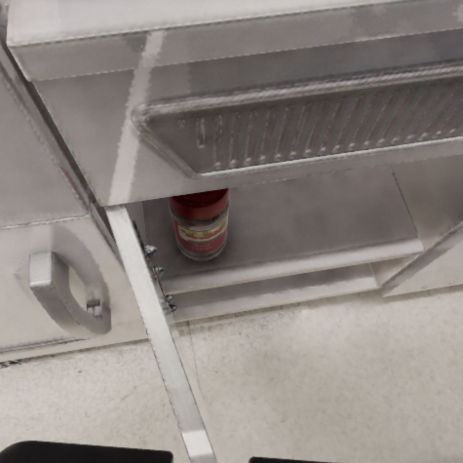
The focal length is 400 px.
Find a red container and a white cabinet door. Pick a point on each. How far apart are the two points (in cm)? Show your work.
Red container: pixel (204, 241), depth ≈ 29.0 cm
White cabinet door: pixel (143, 281), depth ≈ 15.6 cm
Difference across the image ≈ 2.5 cm
Depth difference = 29.0 − 15.6 = 13.4 cm
Total distance = √(difference across the image² + depth difference²) = √(2.5² + 13.4²) = 13.6 cm
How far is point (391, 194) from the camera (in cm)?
35.4
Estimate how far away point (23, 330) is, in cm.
31.3
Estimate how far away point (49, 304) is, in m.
0.197
